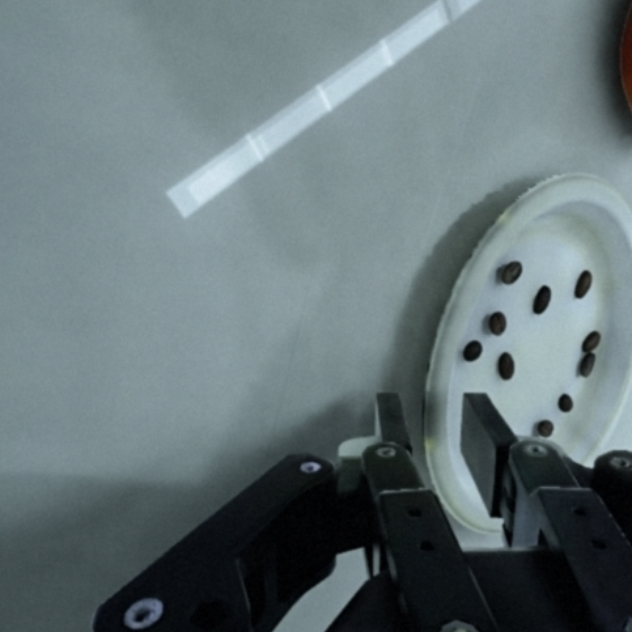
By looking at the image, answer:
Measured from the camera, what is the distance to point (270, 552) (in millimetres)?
101

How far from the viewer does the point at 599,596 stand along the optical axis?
0.07 m

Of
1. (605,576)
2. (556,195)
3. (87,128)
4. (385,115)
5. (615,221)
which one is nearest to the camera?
(605,576)

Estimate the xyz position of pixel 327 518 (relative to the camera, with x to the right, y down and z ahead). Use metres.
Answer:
(0.003, 0.047, 0.118)

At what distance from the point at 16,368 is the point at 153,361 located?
0.03 m

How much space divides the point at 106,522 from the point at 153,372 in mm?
41

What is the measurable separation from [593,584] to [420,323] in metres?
0.12

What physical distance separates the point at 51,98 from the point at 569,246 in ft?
0.65

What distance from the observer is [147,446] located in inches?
5.43

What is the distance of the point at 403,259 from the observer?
173 mm

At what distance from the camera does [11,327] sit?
116 mm

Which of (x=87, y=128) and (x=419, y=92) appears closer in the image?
(x=87, y=128)

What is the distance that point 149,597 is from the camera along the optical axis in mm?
82

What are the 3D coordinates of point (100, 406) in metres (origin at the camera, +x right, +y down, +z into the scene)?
(-0.052, 0.022, 0.129)

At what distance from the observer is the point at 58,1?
0.11 metres

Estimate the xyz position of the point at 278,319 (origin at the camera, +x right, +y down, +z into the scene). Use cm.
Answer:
(-1.1, 0.1, 15.1)

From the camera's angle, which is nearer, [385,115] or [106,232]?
[106,232]

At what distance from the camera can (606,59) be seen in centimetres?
21.1

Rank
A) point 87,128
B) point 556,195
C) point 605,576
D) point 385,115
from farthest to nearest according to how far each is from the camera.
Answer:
point 556,195
point 385,115
point 87,128
point 605,576

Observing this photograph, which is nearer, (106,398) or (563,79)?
(106,398)

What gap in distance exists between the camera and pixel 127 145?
0.398 ft

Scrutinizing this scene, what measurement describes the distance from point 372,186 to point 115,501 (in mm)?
114

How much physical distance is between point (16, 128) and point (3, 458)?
71 mm
